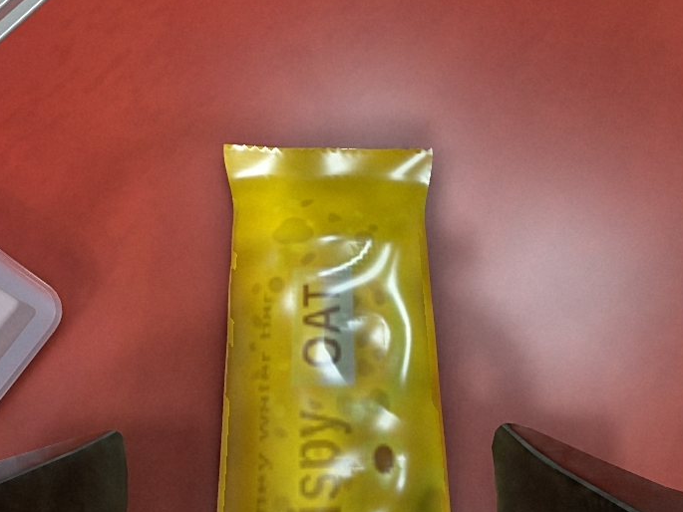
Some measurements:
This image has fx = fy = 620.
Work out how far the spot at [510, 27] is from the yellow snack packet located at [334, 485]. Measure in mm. Estimated: 128 millimetres.
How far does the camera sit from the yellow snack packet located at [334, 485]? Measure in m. 0.120 metres or so.
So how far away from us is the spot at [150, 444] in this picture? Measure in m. Roughly 0.137 metres from the viewpoint.
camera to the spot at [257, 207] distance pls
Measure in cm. About 14.5 centimetres from the camera.
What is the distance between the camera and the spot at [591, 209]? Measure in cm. Around 15.1 centimetres.
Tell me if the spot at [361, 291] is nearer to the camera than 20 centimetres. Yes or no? yes
